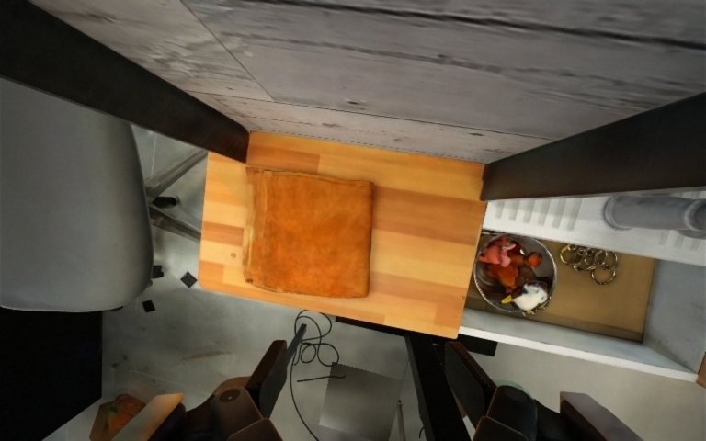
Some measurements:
spatial distance the orange cloth @ (286, 228) to point (303, 213) ... 34 millimetres
camera depth of point (240, 353) ... 1020 millimetres
the orange cloth @ (286, 228) depth from viewpoint ... 336 millimetres
front-most of point (39, 80), the grey faucet @ (614, 214) ... point (39, 80)
lens-to-point (33, 41) distance ... 126 millimetres
Euclidean distance point (240, 353) to the grey faucet @ (614, 214) ... 1234 millimetres
point (33, 41) to point (46, 79) straight line ... 17 millimetres
sensor-to-point (303, 213) distance ... 332 millimetres
